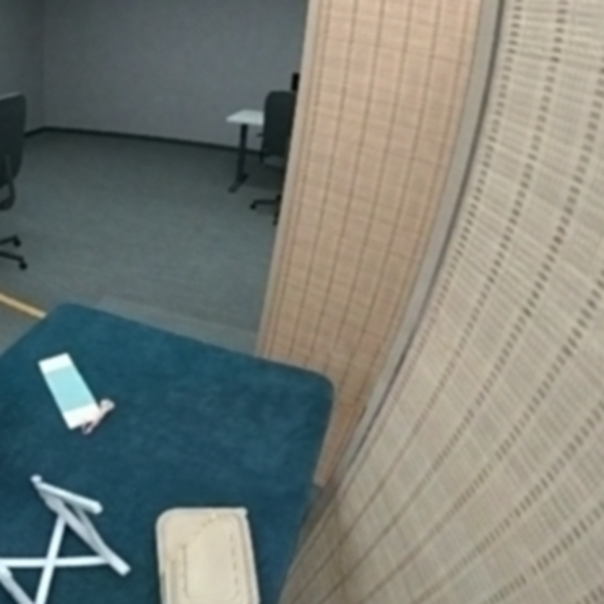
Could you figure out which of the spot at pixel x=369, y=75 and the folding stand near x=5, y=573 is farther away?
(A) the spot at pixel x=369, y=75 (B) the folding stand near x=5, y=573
(A) the spot at pixel x=369, y=75

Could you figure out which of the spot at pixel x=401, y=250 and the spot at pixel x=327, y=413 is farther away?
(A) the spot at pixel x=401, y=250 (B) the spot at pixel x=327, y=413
(A) the spot at pixel x=401, y=250

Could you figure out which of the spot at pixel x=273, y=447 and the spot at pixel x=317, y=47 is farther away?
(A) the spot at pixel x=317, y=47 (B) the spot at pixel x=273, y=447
(A) the spot at pixel x=317, y=47

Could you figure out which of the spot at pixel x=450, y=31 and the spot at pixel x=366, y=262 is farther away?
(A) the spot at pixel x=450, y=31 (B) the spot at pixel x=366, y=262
(B) the spot at pixel x=366, y=262

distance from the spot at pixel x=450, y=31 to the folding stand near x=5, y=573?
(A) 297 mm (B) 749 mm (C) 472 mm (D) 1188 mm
(D) 1188 mm

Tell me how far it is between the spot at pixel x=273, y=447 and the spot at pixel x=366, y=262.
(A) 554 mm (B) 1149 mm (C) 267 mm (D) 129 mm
(A) 554 mm

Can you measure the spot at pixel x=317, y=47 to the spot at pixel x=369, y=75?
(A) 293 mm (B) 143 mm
(B) 143 mm

